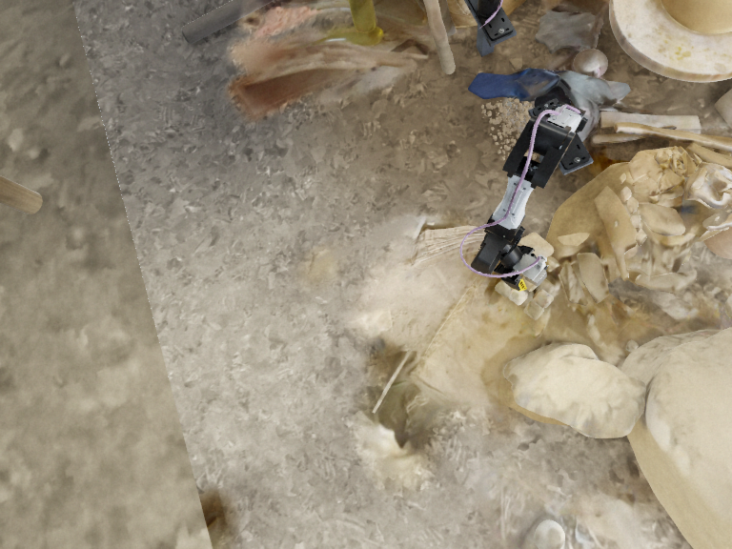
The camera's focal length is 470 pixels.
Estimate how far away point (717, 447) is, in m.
0.902
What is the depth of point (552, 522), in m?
1.131
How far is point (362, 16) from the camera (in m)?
1.551
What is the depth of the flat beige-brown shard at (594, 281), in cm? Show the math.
Physical size ≈ 13.8 cm
Edge pixels: (587, 252), (599, 302)
Size in the image = √((599 - 587)² + (302 - 252)²) = 51 px
Depth = focal length · physical size / size in the image = 470 · 13.8 / 51 = 127.2 cm
